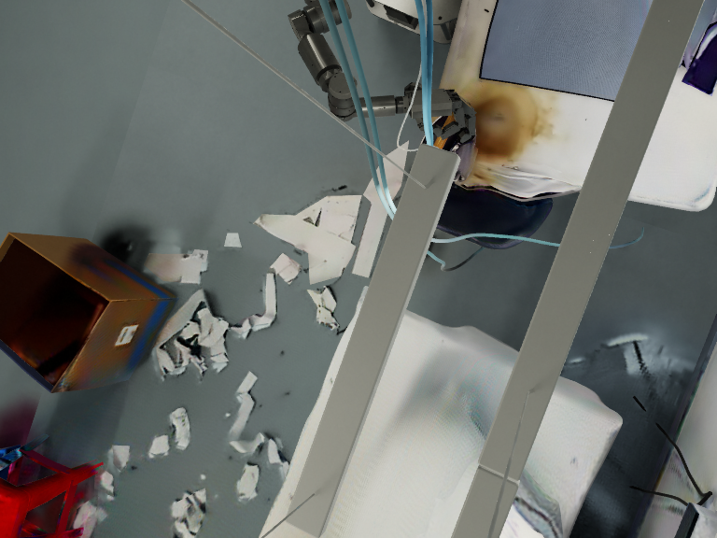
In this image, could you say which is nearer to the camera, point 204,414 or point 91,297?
point 91,297

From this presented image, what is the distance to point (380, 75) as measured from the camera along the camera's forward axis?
2671 millimetres

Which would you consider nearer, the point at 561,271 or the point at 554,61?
the point at 561,271

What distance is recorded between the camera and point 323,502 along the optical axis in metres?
0.968

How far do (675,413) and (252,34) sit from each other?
2264 mm

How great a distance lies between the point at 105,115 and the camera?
3049 mm

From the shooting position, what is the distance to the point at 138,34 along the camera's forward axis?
301.2cm

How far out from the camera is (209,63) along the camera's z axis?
2.900 m

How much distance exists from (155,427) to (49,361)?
1.897 feet

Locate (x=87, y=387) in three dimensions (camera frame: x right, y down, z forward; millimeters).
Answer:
(-1119, 487, 2700)

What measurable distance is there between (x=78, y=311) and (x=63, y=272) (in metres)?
0.170

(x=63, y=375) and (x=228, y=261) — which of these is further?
(x=228, y=261)

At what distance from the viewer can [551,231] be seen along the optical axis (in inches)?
96.79

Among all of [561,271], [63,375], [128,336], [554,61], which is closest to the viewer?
[561,271]

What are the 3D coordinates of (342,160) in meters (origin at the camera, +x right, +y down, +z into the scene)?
(-0.068, -0.450, 2.707)

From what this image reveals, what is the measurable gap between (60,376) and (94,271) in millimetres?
441

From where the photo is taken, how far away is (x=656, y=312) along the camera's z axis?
2345mm

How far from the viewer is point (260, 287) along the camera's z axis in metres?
2.795

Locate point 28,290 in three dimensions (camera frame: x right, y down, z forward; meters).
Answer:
(-1.321, 0.084, 2.621)

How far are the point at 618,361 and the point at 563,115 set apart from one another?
1.055 metres

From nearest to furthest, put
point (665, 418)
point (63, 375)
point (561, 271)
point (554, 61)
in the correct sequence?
point (561, 271) < point (554, 61) < point (665, 418) < point (63, 375)

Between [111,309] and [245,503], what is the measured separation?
1.002 meters

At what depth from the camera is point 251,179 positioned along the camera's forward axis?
2.823m
